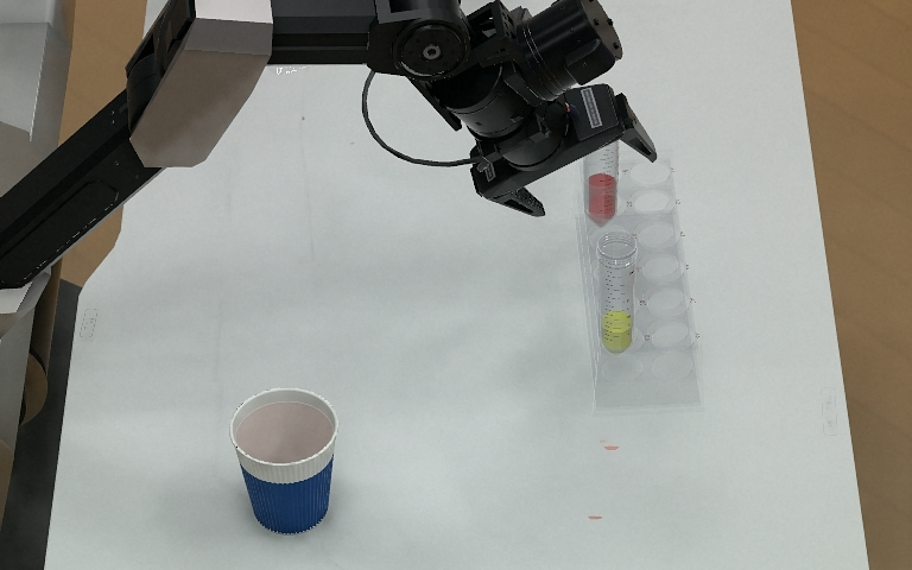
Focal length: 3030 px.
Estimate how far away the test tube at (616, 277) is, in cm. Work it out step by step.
Actual size ≈ 6.8 cm
Endpoints: (616, 230), (616, 317)
Apparent size = 317 - 230 = 87 px
Depth = focal length × actual size / apparent size = 3030 × 6.8 / 87 = 236.8 cm
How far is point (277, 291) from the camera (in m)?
2.374
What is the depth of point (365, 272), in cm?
238.8
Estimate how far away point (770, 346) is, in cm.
231.7
